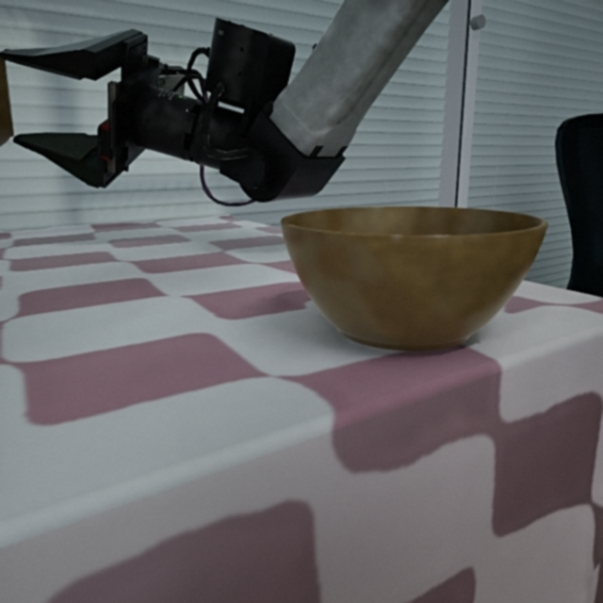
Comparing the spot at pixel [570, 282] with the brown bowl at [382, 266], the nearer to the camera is the brown bowl at [382, 266].
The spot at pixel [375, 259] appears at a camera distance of 176mm.
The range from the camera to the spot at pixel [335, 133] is 380mm.
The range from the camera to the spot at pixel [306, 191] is 428mm.
